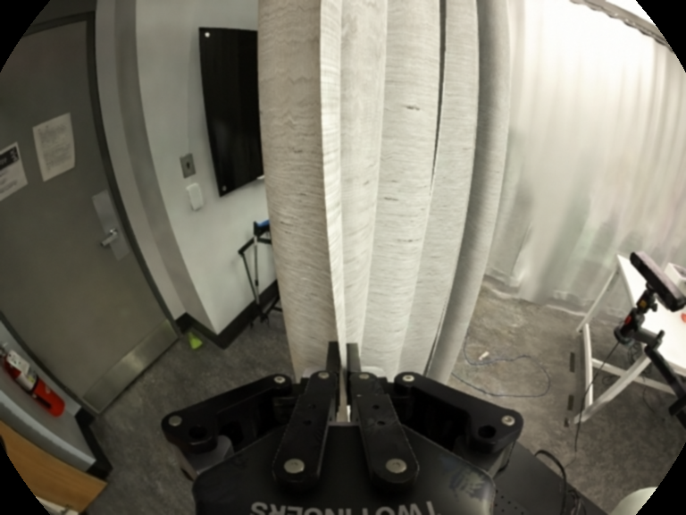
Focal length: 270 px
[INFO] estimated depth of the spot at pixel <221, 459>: 2.4 in
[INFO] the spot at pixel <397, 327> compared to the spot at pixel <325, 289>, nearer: The spot at pixel <325, 289>
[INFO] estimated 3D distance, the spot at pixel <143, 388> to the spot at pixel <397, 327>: 72.9 in
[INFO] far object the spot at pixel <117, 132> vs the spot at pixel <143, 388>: The spot at pixel <143, 388>
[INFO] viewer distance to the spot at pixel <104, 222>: 40.7 in
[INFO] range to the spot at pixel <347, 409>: 5.9 in
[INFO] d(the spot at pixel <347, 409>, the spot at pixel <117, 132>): 63.0 in
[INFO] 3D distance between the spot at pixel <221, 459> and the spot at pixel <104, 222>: 62.9 in
